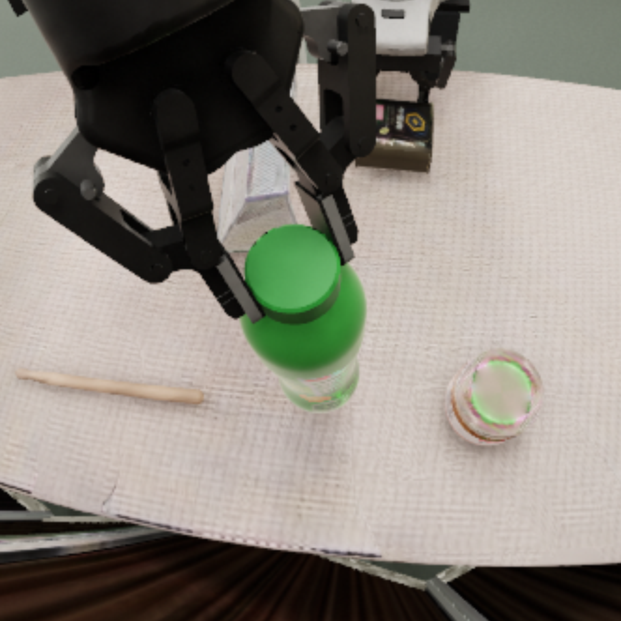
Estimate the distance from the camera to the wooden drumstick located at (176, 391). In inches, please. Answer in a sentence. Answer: The z-distance from the camera to the wooden drumstick located at (176, 391) is 20.7 inches.
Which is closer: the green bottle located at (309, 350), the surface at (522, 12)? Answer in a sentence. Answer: Depth-wise, of the green bottle located at (309, 350) and the surface at (522, 12), the nearer is the green bottle located at (309, 350).
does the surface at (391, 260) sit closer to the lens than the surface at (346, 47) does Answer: No.
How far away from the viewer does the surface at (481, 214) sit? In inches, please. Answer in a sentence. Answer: The z-distance from the camera to the surface at (481, 214) is 22.9 inches.
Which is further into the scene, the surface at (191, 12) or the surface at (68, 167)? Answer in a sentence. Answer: Of the surface at (191, 12) and the surface at (68, 167), the more distant from the viewpoint is the surface at (68, 167).
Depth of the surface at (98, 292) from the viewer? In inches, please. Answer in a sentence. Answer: In camera coordinates, the surface at (98, 292) has a depth of 23.1 inches.
